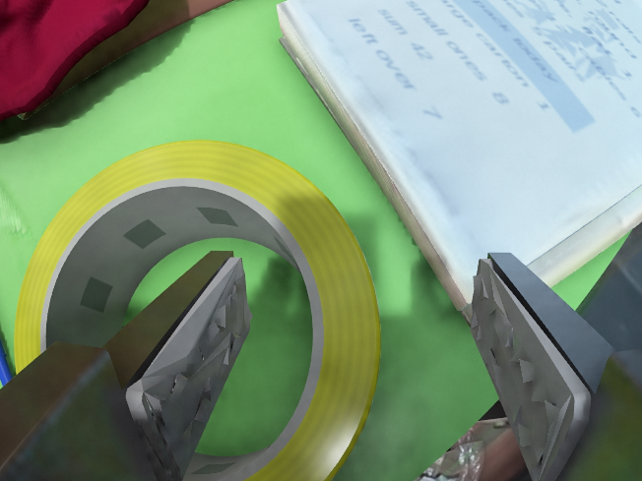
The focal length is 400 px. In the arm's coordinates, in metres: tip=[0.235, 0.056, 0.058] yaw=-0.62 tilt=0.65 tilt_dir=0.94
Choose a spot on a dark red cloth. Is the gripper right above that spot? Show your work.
Dark red cloth: at (0, 78)
Going straight down, the gripper lands at: (359, 312)
Gap right in the image ≈ -0.165 m
Gap up in the image ≈ 0.094 m
Image right, in the arm's axes = (cos(yaw), sin(yaw)) = (cos(-0.62), sin(-0.62)) = (0.814, -0.581)
Image up, in the arm's axes = (-sin(yaw), cos(yaw)) = (0.581, 0.814)
Move = gap right · image right + gap up · image up = -0.165 · (0.814, -0.581) + 0.094 · (0.581, 0.814) = (-0.080, 0.172) m
New position = tip + move = (0.235, 0.056) + (-0.080, 0.172) = (0.155, 0.228) m
Length of the move = √((-0.080)² + 0.172²) = 0.190 m
Lined up (within 0.02 m)? 0.190 ≥ 0.02, so no
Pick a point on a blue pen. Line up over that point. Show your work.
Blue pen: at (0, 366)
Going straight down, the gripper lands at: (359, 312)
Gap right in the image ≈ -0.152 m
Gap up in the image ≈ -0.028 m
Image right, in the arm's axes = (cos(yaw), sin(yaw)) = (cos(-0.62), sin(-0.62)) = (0.814, -0.581)
Image up, in the arm's axes = (-sin(yaw), cos(yaw)) = (0.581, 0.814)
Move = gap right · image right + gap up · image up = -0.152 · (0.814, -0.581) + (-0.028) · (0.581, 0.814) = (-0.140, 0.066) m
New position = tip + move = (0.235, 0.056) + (-0.140, 0.066) = (0.095, 0.122) m
Length of the move = √((-0.140)² + 0.066²) = 0.155 m
Lined up before the move (within 0.02 m)? 0.155 ≥ 0.02, so no
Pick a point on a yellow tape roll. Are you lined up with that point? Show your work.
Yellow tape roll: at (60, 303)
Going straight down, the gripper lands at: (359, 312)
Gap right in the image ≈ -0.088 m
Gap up in the image ≈ -0.002 m
Image right, in the arm's axes = (cos(yaw), sin(yaw)) = (cos(-0.62), sin(-0.62)) = (0.814, -0.581)
Image up, in the arm's axes = (-sin(yaw), cos(yaw)) = (0.581, 0.814)
Move = gap right · image right + gap up · image up = -0.088 · (0.814, -0.581) + (-0.002) · (0.581, 0.814) = (-0.073, 0.049) m
New position = tip + move = (0.235, 0.056) + (-0.073, 0.049) = (0.162, 0.105) m
Length of the move = √((-0.073)² + 0.049²) = 0.088 m
Lined up (within 0.02 m)? 0.088 ≥ 0.02, so no
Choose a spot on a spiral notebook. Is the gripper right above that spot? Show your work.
Spiral notebook: at (561, 76)
Going straight down, the gripper lands at: (359, 312)
Gap right in the image ≈ 0.083 m
Gap up in the image ≈ 0.099 m
Image right, in the arm's axes = (cos(yaw), sin(yaw)) = (cos(-0.62), sin(-0.62)) = (0.814, -0.581)
Image up, in the arm's axes = (-sin(yaw), cos(yaw)) = (0.581, 0.814)
Move = gap right · image right + gap up · image up = 0.083 · (0.814, -0.581) + 0.099 · (0.581, 0.814) = (0.125, 0.032) m
New position = tip + move = (0.235, 0.056) + (0.125, 0.032) = (0.360, 0.088) m
Length of the move = √(0.125² + 0.032²) = 0.129 m
Lined up (within 0.02 m)? 0.129 ≥ 0.02, so no
